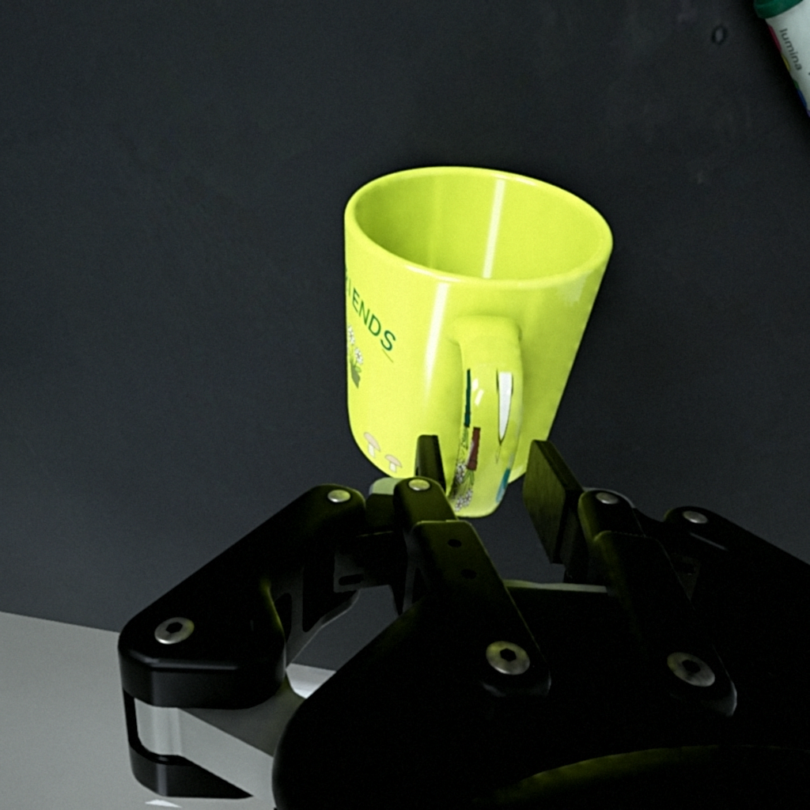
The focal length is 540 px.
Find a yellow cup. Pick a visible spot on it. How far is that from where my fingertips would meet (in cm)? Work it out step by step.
Where the fingertips would meet: pixel (480, 464), depth: about 17.4 cm
Yellow cup: pixel (507, 266), depth: about 22.5 cm
Ahead = object depth - fingertip depth = 22.5 - 17.4 = 5.1 cm
Right of the fingertips: about 1.8 cm
Down from the fingertips: about -7.6 cm
Straight-line distance = sqrt(ahead^2 + right^2 + down^2) = sqrt(5.1^2 + 1.8^2 + (-7.6)^2) = 9.3 cm
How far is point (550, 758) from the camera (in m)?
0.067
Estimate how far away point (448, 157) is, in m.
0.206
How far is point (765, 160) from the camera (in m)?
0.202
